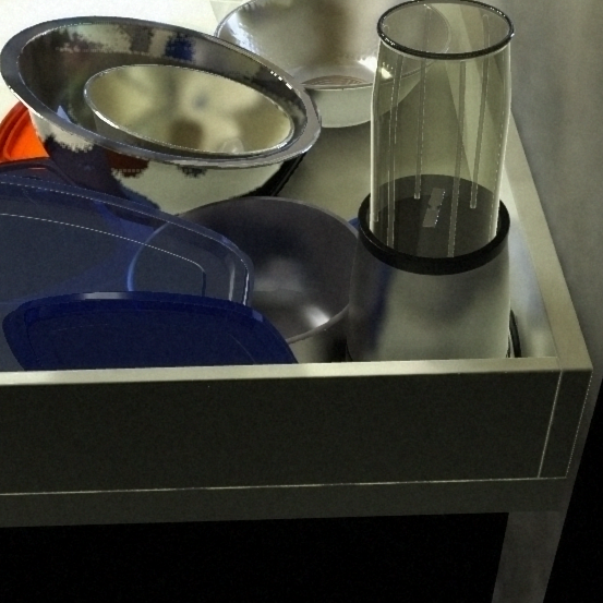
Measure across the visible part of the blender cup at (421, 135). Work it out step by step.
Real span ~ 7.8 cm
Edge pixels: (370, 134), (506, 137)
Span in pixels = sqrt((506 - 370)**2 + (137 - 134)**2) = 136 px
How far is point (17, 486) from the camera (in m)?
0.609
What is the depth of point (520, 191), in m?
0.686
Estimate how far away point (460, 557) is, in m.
0.835
